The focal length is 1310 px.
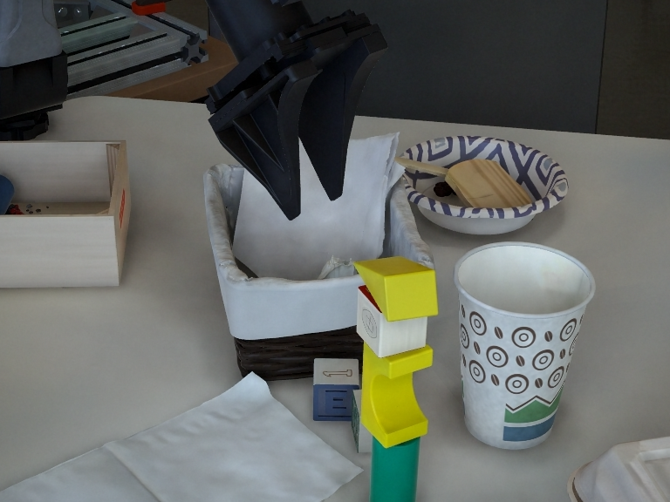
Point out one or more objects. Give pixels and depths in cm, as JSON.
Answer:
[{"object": "number block", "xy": [331, 396], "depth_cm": 86.4}, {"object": "wooden box", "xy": [62, 244], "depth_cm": 99.4}, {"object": "yellow arch block", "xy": [382, 415], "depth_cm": 75.8}, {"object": "patterned paper cup", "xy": [521, 284], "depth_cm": 86.8}]

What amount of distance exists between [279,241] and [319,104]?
141 millimetres

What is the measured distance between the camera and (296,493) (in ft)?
2.654

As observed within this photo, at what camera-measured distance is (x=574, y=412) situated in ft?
2.916

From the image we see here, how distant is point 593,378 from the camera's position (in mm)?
924

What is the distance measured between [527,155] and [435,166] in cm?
8.7

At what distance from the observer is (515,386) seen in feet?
2.690

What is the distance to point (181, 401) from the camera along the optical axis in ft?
2.923

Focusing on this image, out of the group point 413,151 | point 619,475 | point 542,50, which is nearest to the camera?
point 619,475

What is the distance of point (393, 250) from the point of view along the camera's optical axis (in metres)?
0.946

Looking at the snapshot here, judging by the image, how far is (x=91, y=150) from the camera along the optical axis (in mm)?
1095

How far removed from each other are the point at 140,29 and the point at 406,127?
34.9 centimetres

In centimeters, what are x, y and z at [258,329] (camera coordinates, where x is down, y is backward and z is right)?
(5.2, -87.7, -5.1)

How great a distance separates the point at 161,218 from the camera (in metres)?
1.112

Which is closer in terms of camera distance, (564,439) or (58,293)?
(564,439)

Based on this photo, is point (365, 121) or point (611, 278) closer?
point (611, 278)

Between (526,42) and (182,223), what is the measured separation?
0.715 meters

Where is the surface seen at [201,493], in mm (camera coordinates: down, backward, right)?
(149, -806, -82)
